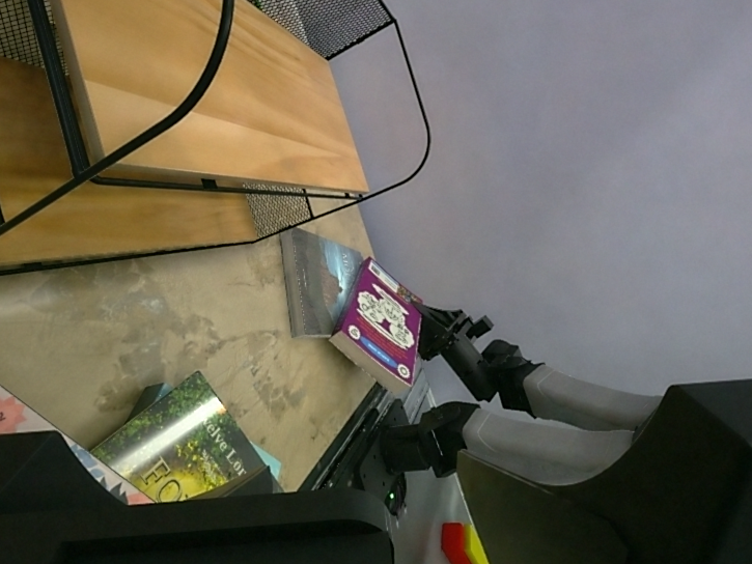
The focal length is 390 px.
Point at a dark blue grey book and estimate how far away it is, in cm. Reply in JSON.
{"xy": [305, 257], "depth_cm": 54.5}
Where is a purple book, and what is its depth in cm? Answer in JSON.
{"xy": [358, 332], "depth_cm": 54.6}
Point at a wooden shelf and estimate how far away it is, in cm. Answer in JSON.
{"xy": [189, 138], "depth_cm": 20.2}
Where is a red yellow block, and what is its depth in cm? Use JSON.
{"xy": [456, 529], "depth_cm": 68.9}
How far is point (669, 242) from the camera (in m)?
0.691
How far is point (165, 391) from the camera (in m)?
0.303
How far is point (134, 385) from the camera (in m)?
0.308
